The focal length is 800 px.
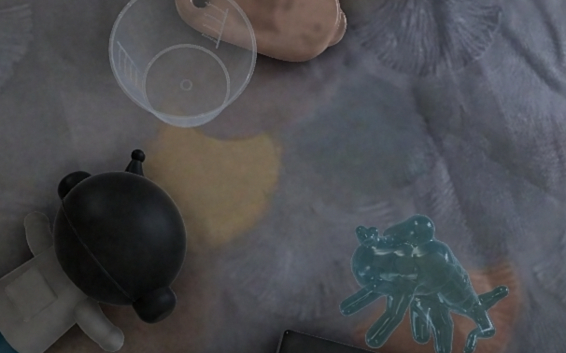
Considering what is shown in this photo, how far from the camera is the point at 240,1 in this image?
269 mm

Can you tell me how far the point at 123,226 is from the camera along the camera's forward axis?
0.224 m

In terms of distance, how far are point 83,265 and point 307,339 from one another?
72 millimetres

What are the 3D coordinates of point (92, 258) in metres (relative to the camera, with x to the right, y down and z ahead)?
(-0.052, 0.022, 0.224)

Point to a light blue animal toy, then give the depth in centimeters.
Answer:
[405, 280], 24.5 centimeters

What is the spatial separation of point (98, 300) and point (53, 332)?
0.017 meters

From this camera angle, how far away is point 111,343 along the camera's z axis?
0.771ft

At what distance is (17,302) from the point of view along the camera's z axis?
232 millimetres

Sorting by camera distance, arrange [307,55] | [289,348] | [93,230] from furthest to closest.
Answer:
1. [307,55]
2. [289,348]
3. [93,230]

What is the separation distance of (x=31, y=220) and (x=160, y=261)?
0.155 feet

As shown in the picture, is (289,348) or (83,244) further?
(289,348)

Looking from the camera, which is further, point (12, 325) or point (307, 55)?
point (307, 55)

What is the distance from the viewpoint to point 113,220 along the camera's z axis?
0.736ft

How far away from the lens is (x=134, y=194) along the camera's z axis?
0.755 feet

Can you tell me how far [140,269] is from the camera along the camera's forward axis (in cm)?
22.6

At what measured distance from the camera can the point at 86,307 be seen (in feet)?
0.770

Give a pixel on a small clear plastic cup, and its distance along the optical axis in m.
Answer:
(158, 39), 0.265 m

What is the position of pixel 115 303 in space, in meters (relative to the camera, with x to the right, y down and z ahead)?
(-0.048, 0.037, 0.235)

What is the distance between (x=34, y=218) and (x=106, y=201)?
0.034 m
